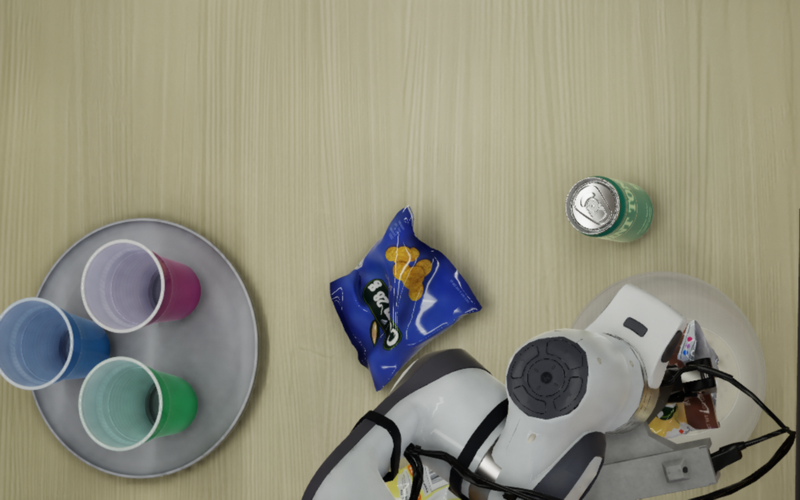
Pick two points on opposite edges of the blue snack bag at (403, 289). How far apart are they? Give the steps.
True size ≈ 12.8 cm
Opposite edges: (346, 335), (445, 256)
Size in pixels = √((445 - 346)² + (335 - 256)²) = 127 px
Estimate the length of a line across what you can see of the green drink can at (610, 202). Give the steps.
True size ≈ 5.6 cm
Opposite edges: (603, 239), (615, 179)
Size in pixels = √((615 - 603)² + (239 - 179)²) = 61 px
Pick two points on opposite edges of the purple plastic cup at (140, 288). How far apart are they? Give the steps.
True size ≈ 8.7 cm
Opposite edges: (128, 239), (149, 324)
Size in pixels = √((149 - 128)² + (324 - 239)²) = 88 px
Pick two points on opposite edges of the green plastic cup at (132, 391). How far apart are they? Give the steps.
True size ≈ 8.8 cm
Opposite edges: (120, 356), (149, 440)
Size in pixels = √((149 - 120)² + (440 - 356)²) = 89 px
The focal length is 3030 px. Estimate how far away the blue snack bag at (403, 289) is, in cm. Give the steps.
Distance from the camera = focal length × true size / size in pixels = 3030 × 12.8 / 127 = 305.4 cm
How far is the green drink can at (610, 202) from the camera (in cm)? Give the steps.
Distance from the camera = focal length × true size / size in pixels = 3030 × 5.6 / 61 = 278.2 cm
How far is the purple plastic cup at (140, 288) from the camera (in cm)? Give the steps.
Distance from the camera = focal length × true size / size in pixels = 3030 × 8.7 / 88 = 299.6 cm
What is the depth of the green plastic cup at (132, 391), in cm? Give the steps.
Distance from the camera = focal length × true size / size in pixels = 3030 × 8.8 / 89 = 299.6 cm
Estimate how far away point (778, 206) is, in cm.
285.1
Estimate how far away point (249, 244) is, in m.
3.059
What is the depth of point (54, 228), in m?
3.146
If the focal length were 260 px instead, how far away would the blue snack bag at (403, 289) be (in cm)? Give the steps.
Distance from the camera = focal length × true size / size in pixels = 260 × 12.8 / 127 = 26.2 cm
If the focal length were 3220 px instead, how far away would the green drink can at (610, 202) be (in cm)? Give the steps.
Distance from the camera = focal length × true size / size in pixels = 3220 × 5.6 / 61 = 295.6 cm
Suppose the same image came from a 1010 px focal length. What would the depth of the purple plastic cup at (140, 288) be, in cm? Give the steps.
Distance from the camera = focal length × true size / size in pixels = 1010 × 8.7 / 88 = 99.9 cm
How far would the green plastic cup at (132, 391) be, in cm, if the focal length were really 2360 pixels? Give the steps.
Distance from the camera = focal length × true size / size in pixels = 2360 × 8.8 / 89 = 233.3 cm
